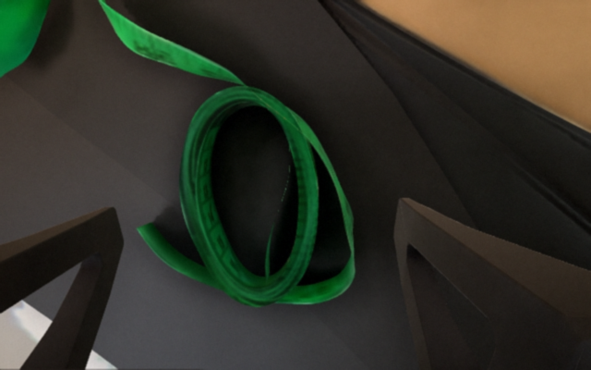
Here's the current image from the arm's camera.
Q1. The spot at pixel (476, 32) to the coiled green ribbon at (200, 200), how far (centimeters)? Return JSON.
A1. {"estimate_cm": 13.1}

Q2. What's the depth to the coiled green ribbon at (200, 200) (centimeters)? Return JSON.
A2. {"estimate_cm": 15.5}

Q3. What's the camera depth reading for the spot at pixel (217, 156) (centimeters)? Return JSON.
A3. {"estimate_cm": 16.8}

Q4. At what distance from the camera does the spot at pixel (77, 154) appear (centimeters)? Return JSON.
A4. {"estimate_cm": 16.9}

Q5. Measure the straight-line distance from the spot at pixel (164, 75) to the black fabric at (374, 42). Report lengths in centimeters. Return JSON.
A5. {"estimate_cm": 8.3}

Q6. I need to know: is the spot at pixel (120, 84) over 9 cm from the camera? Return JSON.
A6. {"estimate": true}

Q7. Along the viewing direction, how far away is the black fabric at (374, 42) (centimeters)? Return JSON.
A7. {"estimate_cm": 17.0}

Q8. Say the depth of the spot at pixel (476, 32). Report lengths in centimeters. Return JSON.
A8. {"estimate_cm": 17.8}

